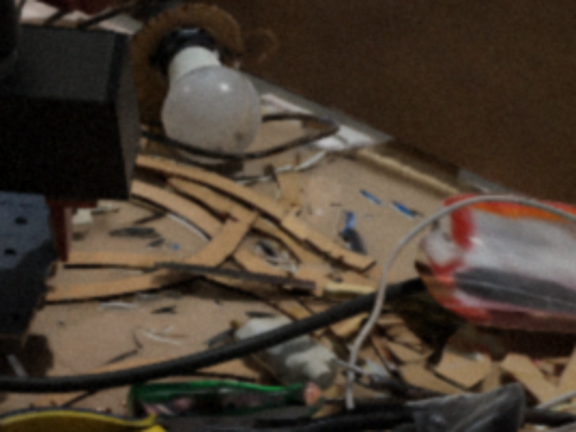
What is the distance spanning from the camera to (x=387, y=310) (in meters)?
1.963

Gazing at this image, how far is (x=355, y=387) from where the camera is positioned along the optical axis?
1.896m

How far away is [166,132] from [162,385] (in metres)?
0.292

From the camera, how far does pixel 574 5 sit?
2087mm

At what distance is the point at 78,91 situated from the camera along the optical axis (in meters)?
1.798

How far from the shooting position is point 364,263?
79.31 inches

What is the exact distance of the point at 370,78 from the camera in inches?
84.82

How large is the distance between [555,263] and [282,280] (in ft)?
0.482

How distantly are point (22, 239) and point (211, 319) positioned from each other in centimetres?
10.7

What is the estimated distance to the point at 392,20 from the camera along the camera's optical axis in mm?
2149

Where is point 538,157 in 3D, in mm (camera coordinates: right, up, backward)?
(141, 33, -2094)

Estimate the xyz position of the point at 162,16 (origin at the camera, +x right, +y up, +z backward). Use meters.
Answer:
(-0.072, 0.114, -2.124)

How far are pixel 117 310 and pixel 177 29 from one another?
24.4 centimetres

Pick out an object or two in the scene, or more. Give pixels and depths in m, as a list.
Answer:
- white led bulb [205, 65]: 2.097 m
- flat tan strip [295, 194]: 2.082 m

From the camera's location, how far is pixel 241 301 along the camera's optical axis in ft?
6.462
